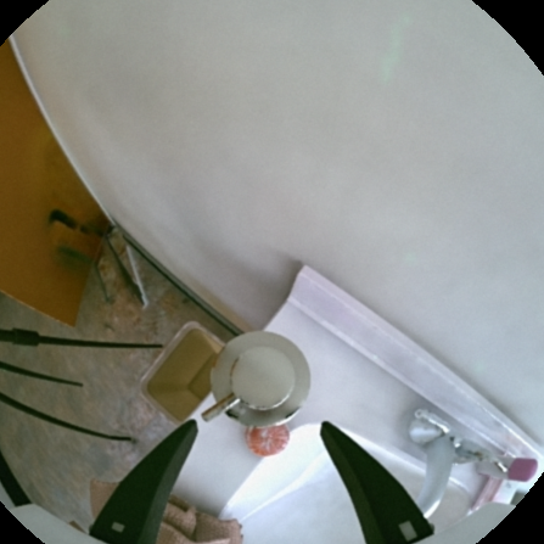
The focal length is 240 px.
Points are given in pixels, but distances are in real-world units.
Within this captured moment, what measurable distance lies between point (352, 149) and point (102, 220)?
174.2 centimetres

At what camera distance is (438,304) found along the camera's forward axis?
16.9 cm

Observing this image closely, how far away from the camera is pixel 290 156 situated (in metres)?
0.161

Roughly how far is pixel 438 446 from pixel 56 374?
1725mm

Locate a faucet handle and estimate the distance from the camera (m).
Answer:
(431, 430), 0.188 m

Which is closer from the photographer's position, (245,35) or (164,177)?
(245,35)

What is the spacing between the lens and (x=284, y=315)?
11.83 inches

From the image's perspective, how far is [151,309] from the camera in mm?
1167

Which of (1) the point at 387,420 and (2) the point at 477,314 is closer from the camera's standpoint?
(2) the point at 477,314

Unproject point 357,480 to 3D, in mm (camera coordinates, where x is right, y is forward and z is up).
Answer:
(42, 77, -98)

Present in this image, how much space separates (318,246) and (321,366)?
150mm

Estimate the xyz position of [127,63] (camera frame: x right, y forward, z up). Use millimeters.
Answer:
(-153, 152, 228)

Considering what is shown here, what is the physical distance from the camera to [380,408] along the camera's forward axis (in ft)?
0.819

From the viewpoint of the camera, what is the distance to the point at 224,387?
0.137m

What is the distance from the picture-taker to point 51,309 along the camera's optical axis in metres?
0.872

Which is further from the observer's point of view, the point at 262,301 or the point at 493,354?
the point at 262,301

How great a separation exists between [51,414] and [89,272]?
3.200ft

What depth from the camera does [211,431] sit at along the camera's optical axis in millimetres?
230
